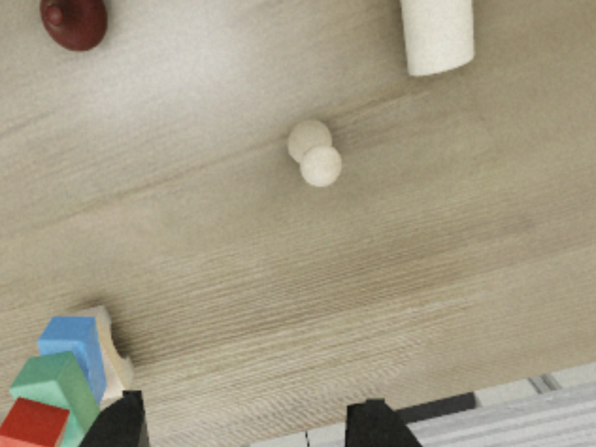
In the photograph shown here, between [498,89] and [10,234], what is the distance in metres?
0.31

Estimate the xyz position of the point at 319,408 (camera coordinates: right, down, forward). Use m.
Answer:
(0.017, 0.151, 0.373)

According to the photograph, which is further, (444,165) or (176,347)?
(176,347)

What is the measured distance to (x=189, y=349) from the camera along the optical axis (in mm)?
341

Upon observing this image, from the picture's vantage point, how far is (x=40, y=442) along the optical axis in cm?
21.8

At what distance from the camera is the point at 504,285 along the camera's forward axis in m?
0.35

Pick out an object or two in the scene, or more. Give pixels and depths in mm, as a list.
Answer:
- blue block [87,340]: 273 mm
- natural wood bridge block [115,368]: 310 mm

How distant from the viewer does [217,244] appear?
12.32 inches

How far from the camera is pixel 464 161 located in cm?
31.1

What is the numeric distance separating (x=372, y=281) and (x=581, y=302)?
14.7cm

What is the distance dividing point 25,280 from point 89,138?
4.41 inches

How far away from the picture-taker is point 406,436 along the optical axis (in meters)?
0.11

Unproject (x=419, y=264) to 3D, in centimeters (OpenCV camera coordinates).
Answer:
(7.9, 3.1, 33.3)

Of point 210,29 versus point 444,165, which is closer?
point 210,29

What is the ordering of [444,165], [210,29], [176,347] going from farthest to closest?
[176,347] > [444,165] > [210,29]

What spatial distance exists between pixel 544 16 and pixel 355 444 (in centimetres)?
25.9

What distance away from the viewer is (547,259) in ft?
1.12

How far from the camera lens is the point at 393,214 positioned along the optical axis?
0.32 m
